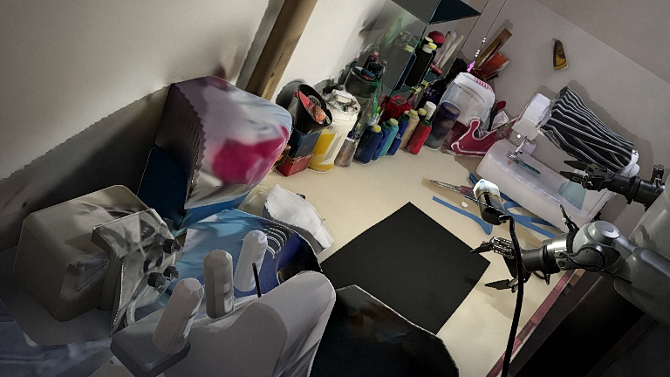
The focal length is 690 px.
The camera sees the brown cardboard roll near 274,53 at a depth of 1.39m.
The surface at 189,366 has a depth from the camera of 1.03m.
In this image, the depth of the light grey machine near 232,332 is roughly 0.95m.
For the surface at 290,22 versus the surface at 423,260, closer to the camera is the surface at 290,22.
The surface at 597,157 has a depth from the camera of 1.96m.
